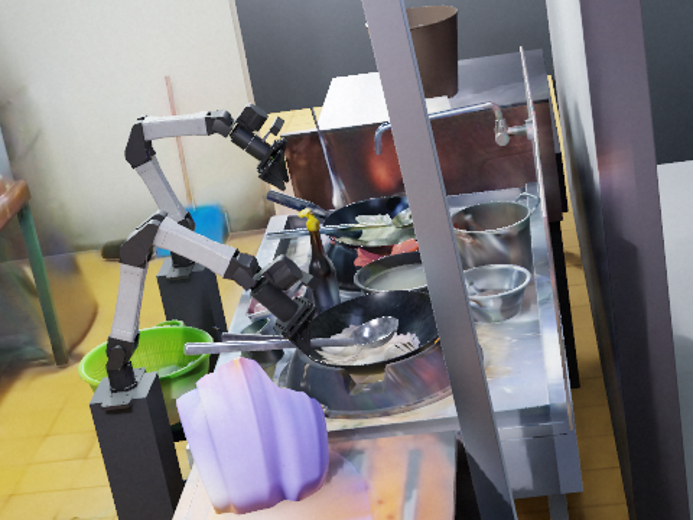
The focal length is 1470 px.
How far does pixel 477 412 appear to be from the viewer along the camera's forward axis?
2928 mm

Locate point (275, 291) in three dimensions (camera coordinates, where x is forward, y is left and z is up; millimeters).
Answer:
(3407, 165, -72)

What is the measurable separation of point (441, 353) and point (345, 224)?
0.994m

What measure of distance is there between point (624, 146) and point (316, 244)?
93.9cm

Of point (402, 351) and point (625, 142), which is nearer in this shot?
point (625, 142)

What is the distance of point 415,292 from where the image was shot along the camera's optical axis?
12.110 ft

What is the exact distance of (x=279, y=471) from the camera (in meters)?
2.802

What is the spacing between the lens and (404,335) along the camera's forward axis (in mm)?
3637

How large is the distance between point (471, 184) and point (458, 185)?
0.041 m

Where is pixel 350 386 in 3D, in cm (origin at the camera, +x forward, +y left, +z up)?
(342.2, -0.8, -29.3)

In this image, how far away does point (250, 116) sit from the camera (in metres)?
4.105

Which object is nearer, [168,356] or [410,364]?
[410,364]

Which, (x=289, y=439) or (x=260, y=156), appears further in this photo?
(x=260, y=156)

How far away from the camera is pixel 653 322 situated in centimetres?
339.4

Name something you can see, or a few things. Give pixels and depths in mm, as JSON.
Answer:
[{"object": "long silver metal ladle", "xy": [367, 337], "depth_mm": 3583}, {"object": "plastic bag", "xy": [237, 403], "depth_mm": 2776}]

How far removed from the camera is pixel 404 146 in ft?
9.005

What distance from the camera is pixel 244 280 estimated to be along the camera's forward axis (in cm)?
337.8

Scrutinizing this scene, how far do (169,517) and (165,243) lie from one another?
70.7 cm
